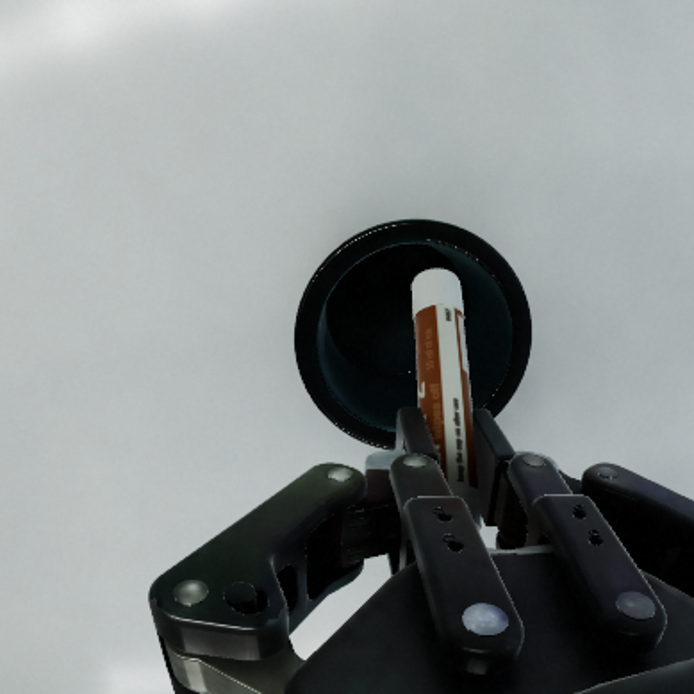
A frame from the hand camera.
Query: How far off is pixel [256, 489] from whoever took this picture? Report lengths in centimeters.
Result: around 34.6 centimeters
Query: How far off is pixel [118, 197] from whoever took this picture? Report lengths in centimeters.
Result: around 29.5 centimeters
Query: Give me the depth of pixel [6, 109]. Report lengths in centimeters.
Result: around 27.6 centimeters
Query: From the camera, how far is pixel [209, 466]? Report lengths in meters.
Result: around 0.341 meters
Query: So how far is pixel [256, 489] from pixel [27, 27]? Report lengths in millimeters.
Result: around 349 millimeters
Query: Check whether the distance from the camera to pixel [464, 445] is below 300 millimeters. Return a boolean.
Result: true
